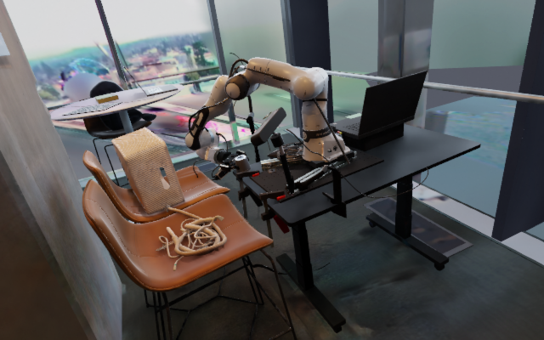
Measured from the camera, the black laptop at column 399, row 104 is 1.57 m away.
The distance between the lens and the brown leather chair at column 139, row 263 is 1.03 m.
As far as I can tell, point column 454, row 146 is 1.53 m from the camera.
Point column 208, row 155 lies at roughly 1.63 m from the camera.
The actual distance between the black laptop at column 399, row 104 and point column 101, row 108 is close to 1.77 m.
Relative to the camera, point column 67, row 110 sits at a depth of 2.21 m.
